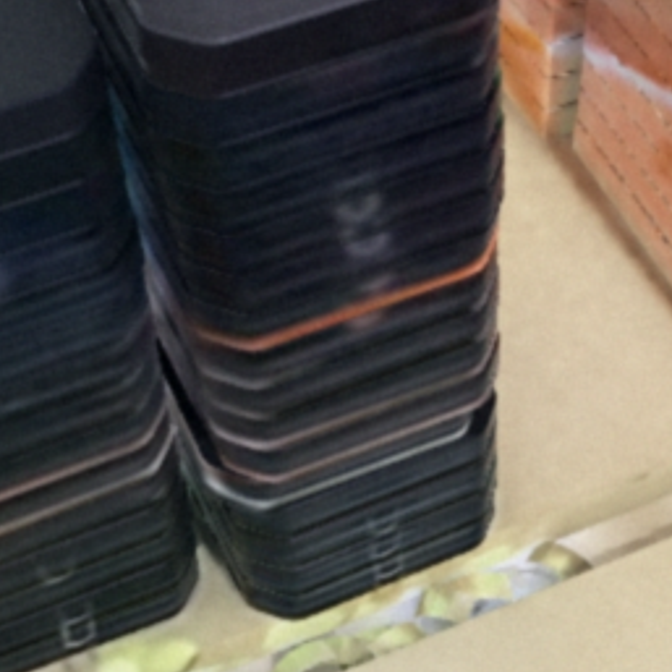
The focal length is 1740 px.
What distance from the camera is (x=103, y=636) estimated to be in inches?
20.76

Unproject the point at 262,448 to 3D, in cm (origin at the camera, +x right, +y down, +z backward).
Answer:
(-2.0, 3.0, -46.8)

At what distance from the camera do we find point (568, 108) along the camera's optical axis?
0.65 metres

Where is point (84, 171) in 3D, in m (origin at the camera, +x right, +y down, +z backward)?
(-0.056, -0.037, -0.392)

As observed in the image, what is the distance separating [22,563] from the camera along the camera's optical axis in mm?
484

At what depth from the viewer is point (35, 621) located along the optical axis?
506 millimetres

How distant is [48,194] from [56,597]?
156 mm

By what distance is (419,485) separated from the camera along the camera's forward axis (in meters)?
0.51

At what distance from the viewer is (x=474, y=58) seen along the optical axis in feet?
1.29

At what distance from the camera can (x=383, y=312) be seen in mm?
444

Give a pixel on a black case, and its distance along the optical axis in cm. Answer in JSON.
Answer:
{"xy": [84, 610], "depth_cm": 51.2}

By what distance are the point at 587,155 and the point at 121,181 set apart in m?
0.28

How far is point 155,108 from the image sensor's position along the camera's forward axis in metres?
0.38

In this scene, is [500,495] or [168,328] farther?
[500,495]

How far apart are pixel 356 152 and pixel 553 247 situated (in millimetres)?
241

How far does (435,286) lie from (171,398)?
0.315 feet
